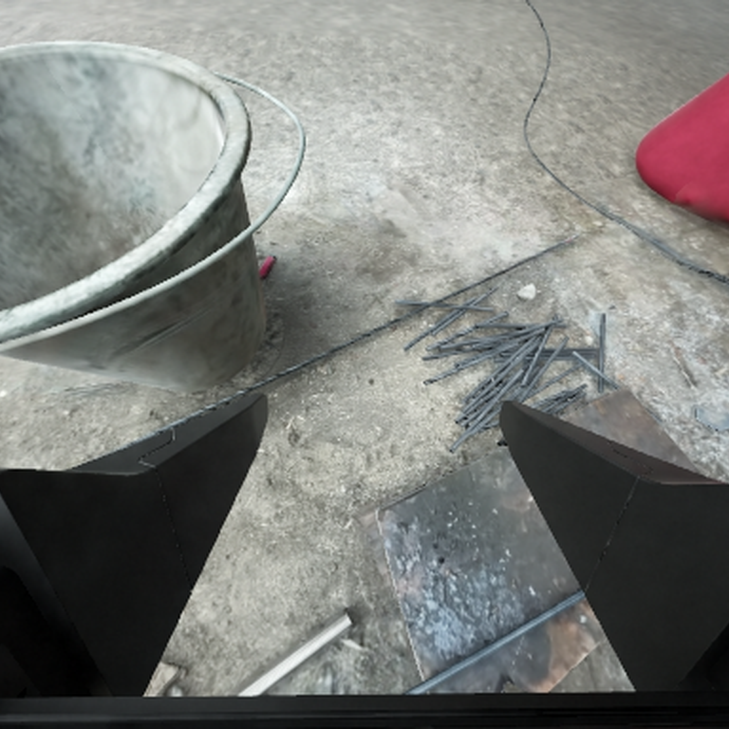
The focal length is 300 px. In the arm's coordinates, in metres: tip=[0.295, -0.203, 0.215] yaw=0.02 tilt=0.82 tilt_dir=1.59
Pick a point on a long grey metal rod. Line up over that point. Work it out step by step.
Long grey metal rod: pixel (488, 648)
Where the gripper would land: (366, 474)
Error right in the picture ~ 0.097 m
Error up in the picture ~ -0.132 m
Picture right, in the arm's axes = (cos(yaw), sin(yaw)) = (cos(0.02), sin(0.02)) = (1.000, 0.020)
Picture up, in the arm's axes = (-sin(yaw), cos(yaw)) = (-0.020, 1.000)
Move = error right * picture right + error up * picture up = 0.097 * (1.000, 0.020) + (-0.132) * (-0.020, 1.000) = (0.100, -0.130) m
Target = tip + move = (0.295, -0.203) + (0.100, -0.130) = (0.395, -0.333) m
Distance to move = sqrt(0.100**2 + (-0.130)**2) = 0.164 m
Lined up to begin with (within 0.02 m)? 0.164 >= 0.02, so no
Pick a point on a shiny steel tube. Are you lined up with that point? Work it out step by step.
Shiny steel tube: pixel (304, 652)
Where the gripper would land: (366, 474)
Error right in the picture ~ -0.053 m
Error up in the picture ~ -0.154 m
Picture right, in the arm's axes = (cos(yaw), sin(yaw)) = (cos(0.02), sin(0.02)) = (1.000, 0.020)
Picture up, in the arm's axes = (-sin(yaw), cos(yaw)) = (-0.020, 1.000)
Move = error right * picture right + error up * picture up = -0.053 * (1.000, 0.020) + (-0.154) * (-0.020, 1.000) = (-0.050, -0.155) m
Target = tip + move = (0.295, -0.203) + (-0.050, -0.155) = (0.245, -0.358) m
Distance to move = sqrt((-0.050)**2 + (-0.155)**2) = 0.163 m
Lined up (within 0.02 m)? 0.163 >= 0.02, so no
